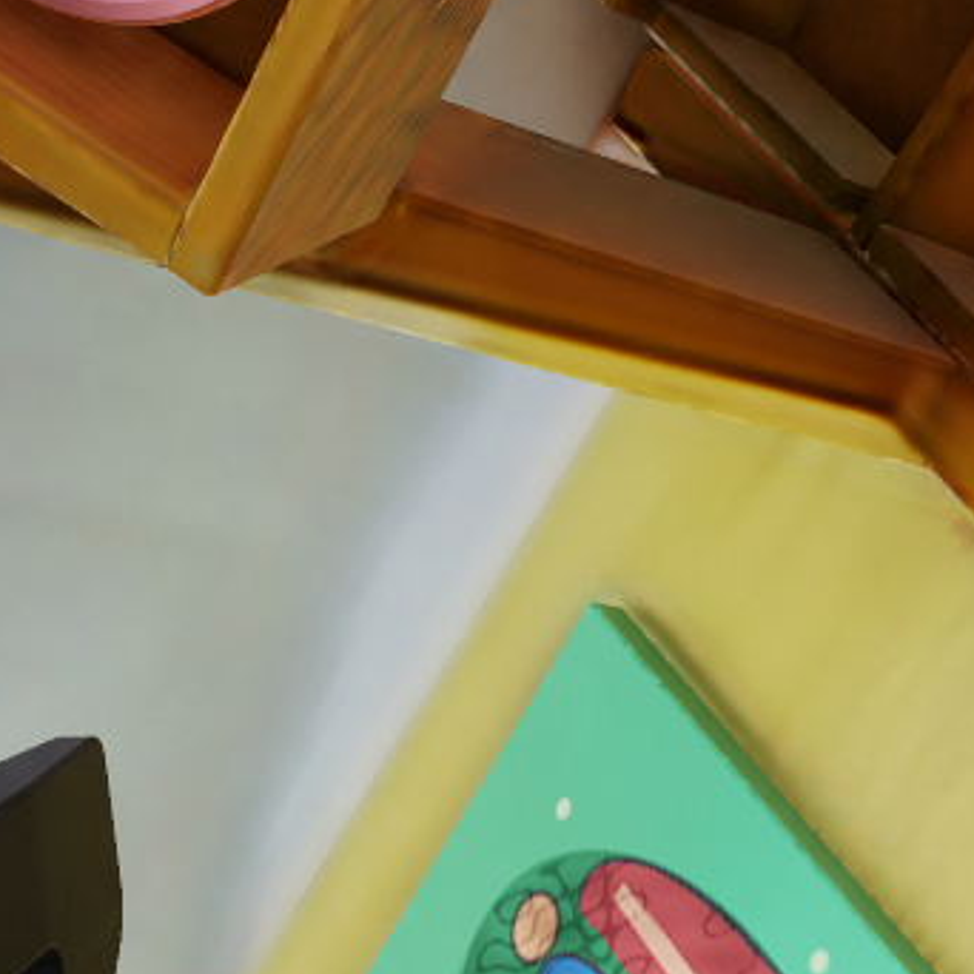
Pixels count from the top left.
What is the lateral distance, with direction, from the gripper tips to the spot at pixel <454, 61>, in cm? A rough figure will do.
left 2 cm
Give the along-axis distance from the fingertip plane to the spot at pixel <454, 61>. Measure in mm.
~156 mm
